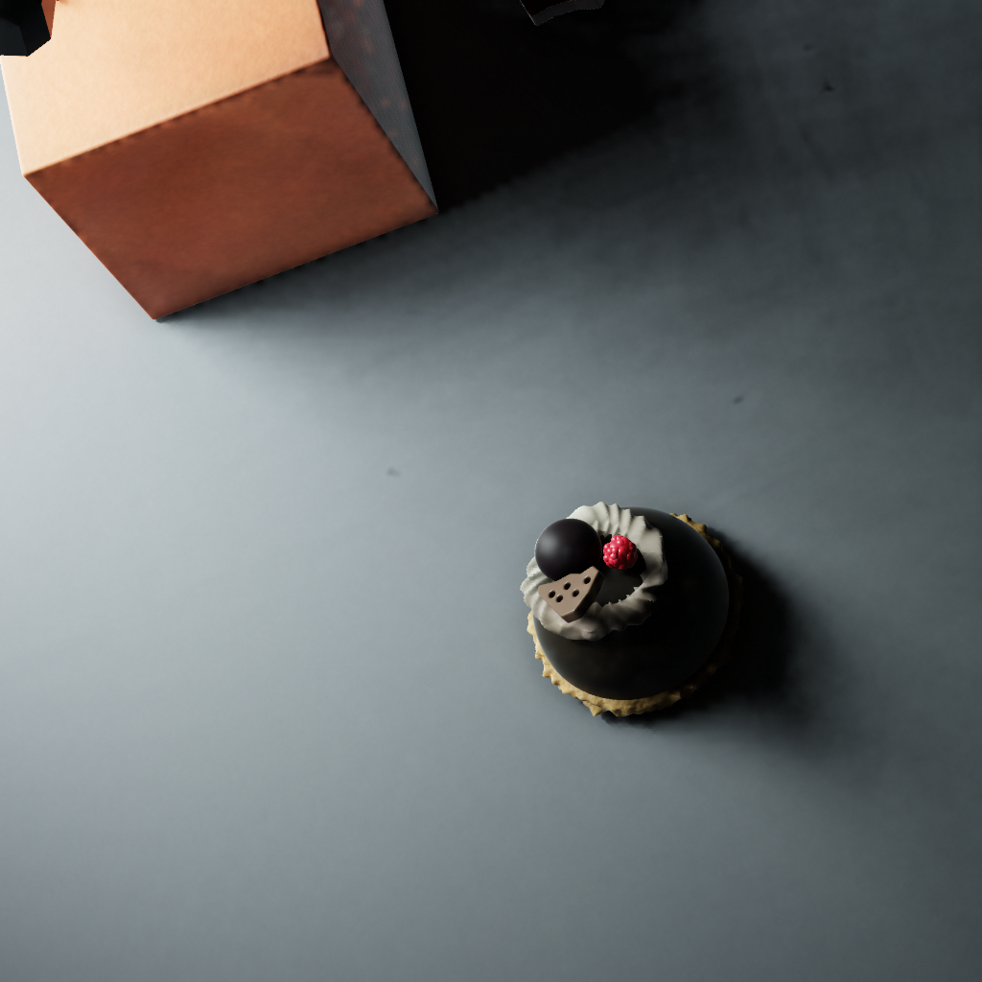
Planning a pinch grasp on the toy tart: how wide is it, in millimeters? Answer: 63
